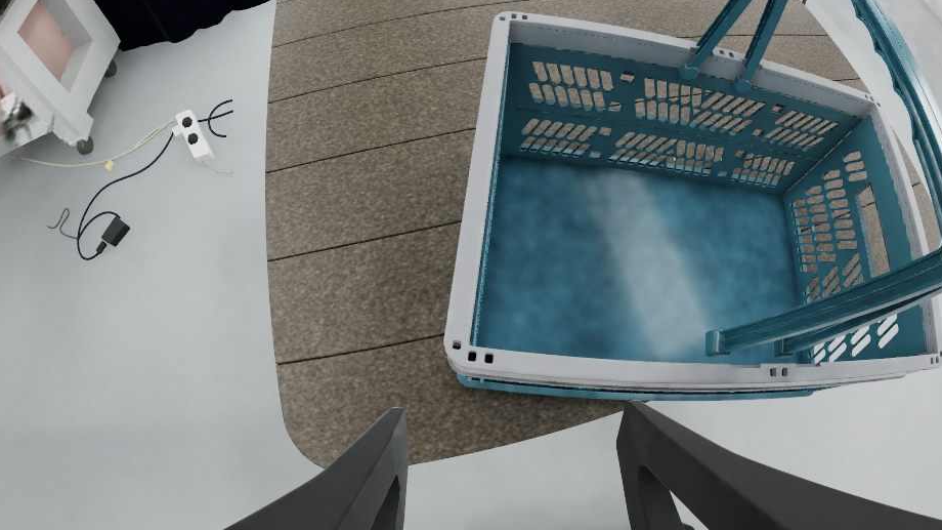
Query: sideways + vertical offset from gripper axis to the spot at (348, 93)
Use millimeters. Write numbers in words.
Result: left: one hundred twenty-nine millimetres; up: sixty-three millimetres
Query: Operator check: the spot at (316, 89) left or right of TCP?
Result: left
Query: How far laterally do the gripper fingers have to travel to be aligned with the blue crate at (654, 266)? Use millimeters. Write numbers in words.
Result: right: one hundred thirty-five millimetres
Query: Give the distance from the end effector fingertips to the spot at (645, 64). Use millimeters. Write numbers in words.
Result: two hundred forty millimetres
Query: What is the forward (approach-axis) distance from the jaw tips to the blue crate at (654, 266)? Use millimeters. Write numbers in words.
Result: two hundred thirty-four millimetres
